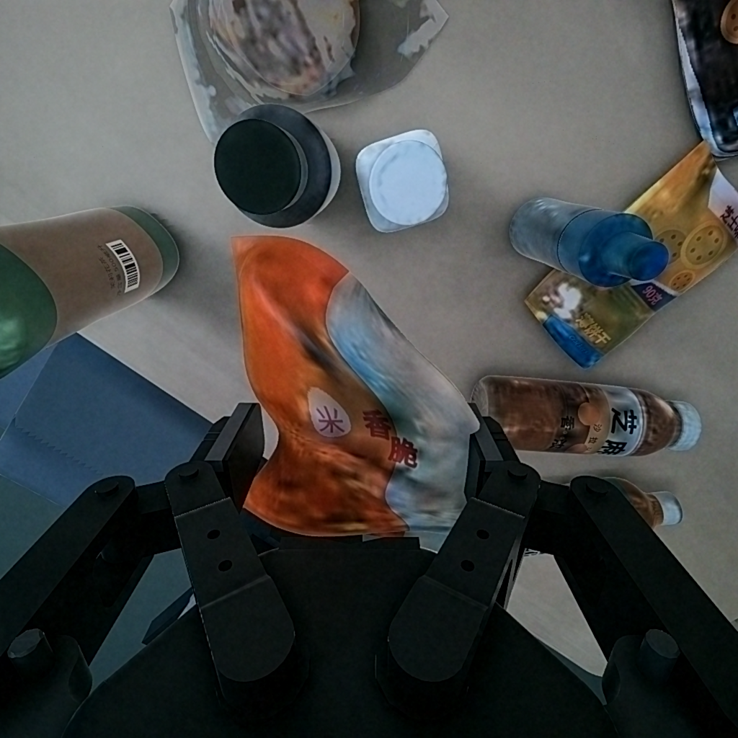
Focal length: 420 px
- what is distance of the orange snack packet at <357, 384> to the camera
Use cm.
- 12.5 cm
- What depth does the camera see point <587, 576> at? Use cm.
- 10.5 cm
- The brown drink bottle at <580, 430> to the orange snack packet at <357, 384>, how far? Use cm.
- 26.5 cm
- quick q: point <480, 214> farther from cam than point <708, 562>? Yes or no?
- no
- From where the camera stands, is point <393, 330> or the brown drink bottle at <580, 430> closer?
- point <393, 330>
